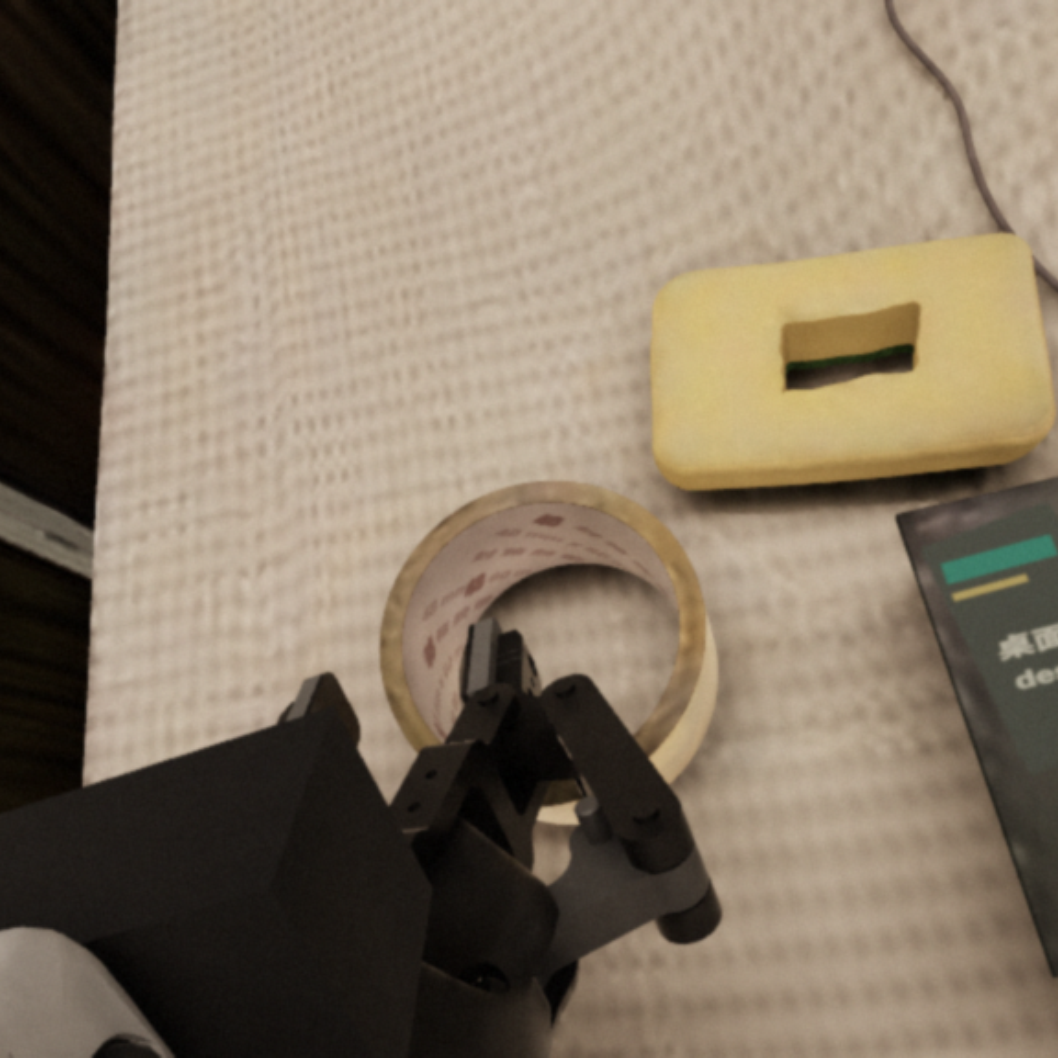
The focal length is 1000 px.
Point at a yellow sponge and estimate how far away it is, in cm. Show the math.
Pixel: (700, 428)
Opposite edges: (652, 389), (1046, 342)
Size in pixels = √((1046 − 652)² + (389 − 342)²) = 397 px
True size ≈ 11.2 cm
Depth = focal length × true size ÷ size in pixels = 1000 × 11.2 ÷ 397 = 28.2 cm
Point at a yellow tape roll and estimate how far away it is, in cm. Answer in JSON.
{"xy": [434, 590], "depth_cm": 29.2}
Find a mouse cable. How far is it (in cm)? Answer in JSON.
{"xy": [989, 197], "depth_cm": 33.2}
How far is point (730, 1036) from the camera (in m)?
0.272
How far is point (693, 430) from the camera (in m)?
0.300
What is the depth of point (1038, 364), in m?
0.280
